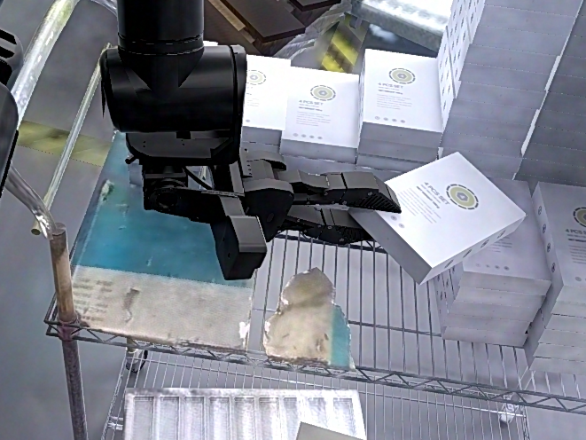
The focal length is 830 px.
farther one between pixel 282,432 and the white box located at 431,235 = Pixel 282,432.
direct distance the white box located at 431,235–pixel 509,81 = 13.0 inches.
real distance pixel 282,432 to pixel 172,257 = 26.1 inches.
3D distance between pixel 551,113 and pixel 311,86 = 14.6 inches.
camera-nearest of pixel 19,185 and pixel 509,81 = Pixel 19,185.
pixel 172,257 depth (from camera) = 47.7 inches.
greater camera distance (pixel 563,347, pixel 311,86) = Pixel 311,86.
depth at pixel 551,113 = 44.8 inches.
